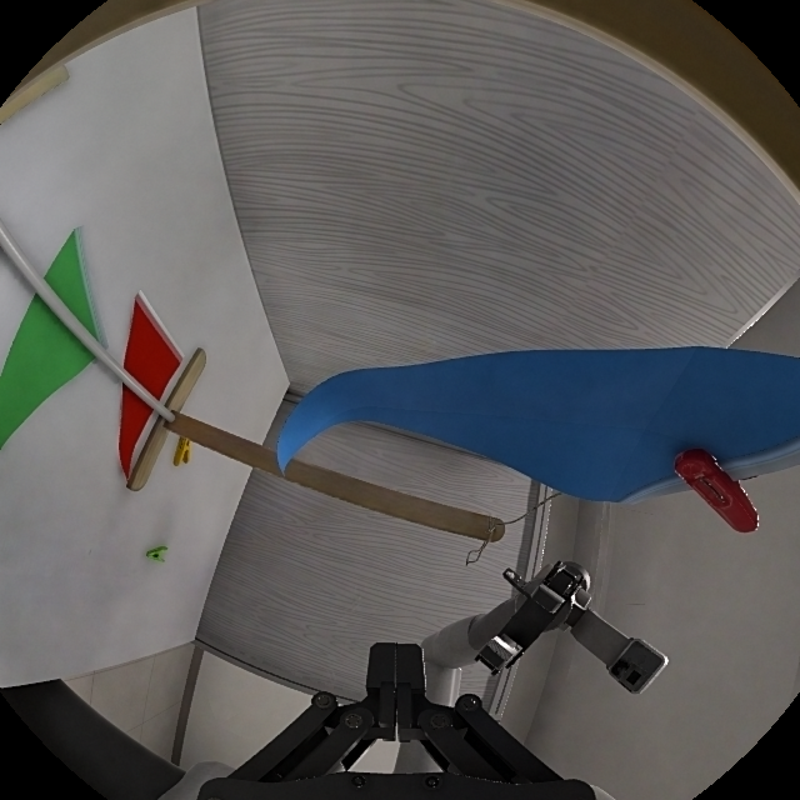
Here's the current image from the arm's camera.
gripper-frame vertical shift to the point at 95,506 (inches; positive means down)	3.5
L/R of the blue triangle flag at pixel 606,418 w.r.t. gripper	right
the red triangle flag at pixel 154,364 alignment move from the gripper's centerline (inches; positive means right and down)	[-12.1, -2.3]
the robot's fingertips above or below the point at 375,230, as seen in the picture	below
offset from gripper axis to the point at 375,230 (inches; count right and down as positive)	[-1.2, -8.4]
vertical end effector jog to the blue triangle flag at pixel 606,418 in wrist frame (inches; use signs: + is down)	-3.0
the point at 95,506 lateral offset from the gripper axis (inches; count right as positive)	-14.2
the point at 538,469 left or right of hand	right
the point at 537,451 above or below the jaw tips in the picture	above
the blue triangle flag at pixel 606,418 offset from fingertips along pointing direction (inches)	0.6
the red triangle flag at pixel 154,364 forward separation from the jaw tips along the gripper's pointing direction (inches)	10.9
